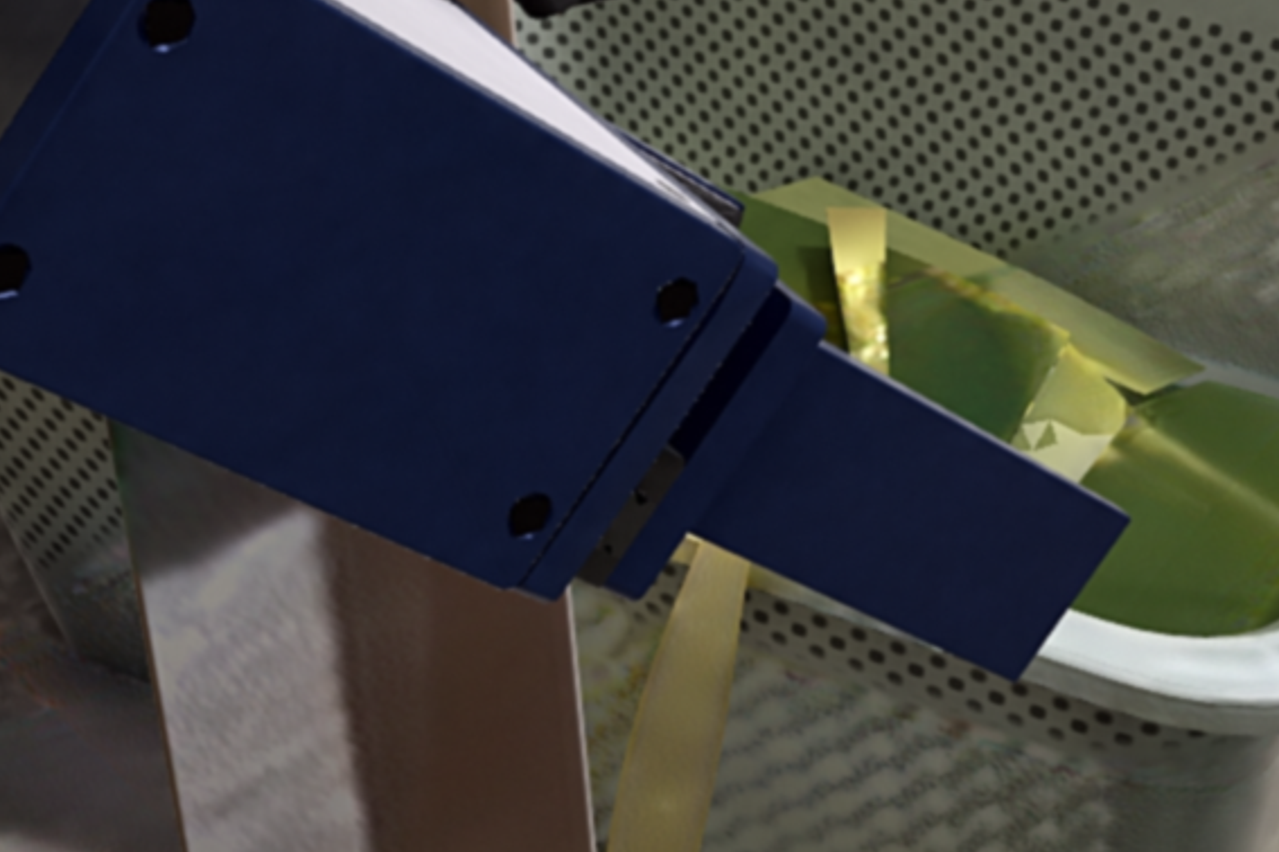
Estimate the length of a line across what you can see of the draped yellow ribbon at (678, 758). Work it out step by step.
Physical size ≈ 2.1 cm
Endpoints: (627, 750), (717, 765)
Apparent size = √((717 − 627)² + (765 − 750)²) = 91 px
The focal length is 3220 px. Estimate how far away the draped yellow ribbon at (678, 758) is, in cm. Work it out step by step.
Depth = focal length × physical size ÷ apparent size = 3220 × 2.1 ÷ 91 = 74.3 cm
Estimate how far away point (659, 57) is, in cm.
116.1
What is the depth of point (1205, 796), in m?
0.760
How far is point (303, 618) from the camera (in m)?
0.626
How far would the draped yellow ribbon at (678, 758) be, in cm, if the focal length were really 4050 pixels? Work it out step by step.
Depth = focal length × physical size ÷ apparent size = 4050 × 2.1 ÷ 91 = 93.5 cm
